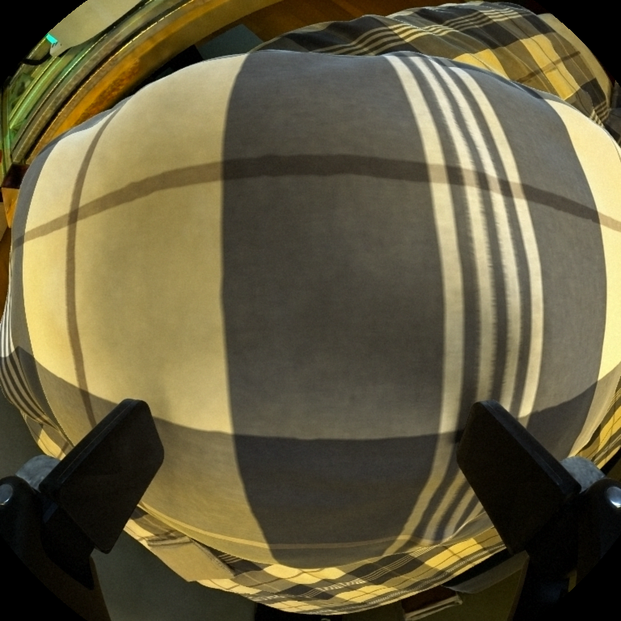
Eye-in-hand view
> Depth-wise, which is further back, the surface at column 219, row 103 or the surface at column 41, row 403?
surface at column 41, row 403
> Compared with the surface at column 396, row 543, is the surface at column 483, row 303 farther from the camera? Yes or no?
No.
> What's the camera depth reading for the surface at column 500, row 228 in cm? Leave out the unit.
6.3
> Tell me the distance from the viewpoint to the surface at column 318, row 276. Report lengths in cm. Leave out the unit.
6.7
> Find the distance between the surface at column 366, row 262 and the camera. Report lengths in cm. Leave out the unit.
6.6
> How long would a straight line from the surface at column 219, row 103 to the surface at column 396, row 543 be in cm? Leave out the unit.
20.1
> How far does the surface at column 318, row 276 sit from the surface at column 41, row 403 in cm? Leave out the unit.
22.9
